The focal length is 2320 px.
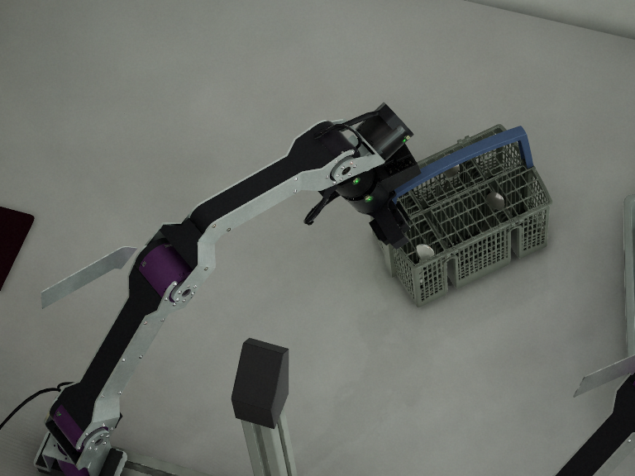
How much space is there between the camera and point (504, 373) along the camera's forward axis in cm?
315.6

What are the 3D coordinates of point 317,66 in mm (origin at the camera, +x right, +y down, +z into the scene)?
(1, -253, 3432)

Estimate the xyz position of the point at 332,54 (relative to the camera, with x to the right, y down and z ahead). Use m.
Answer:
(0.023, -0.271, 3.441)

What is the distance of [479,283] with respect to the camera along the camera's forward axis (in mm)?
3228

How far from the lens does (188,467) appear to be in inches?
122.84

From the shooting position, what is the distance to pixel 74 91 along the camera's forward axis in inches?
135.53

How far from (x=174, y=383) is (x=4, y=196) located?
15.91 inches

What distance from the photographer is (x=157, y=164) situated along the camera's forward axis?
3.37 m

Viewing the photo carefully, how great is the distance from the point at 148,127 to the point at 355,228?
0.35 metres

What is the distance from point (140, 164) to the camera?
11.052 feet

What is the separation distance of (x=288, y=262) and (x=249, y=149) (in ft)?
0.66

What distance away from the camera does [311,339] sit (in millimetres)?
3204

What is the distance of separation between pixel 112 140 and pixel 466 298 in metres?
0.58

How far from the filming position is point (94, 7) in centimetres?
351.7

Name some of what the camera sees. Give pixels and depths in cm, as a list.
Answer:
- grey cutlery basket (518, 196): 324.4 cm

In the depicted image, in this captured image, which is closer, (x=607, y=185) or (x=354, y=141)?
(x=354, y=141)

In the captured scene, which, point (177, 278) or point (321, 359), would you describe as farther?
point (321, 359)

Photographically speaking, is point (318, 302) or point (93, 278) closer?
point (93, 278)
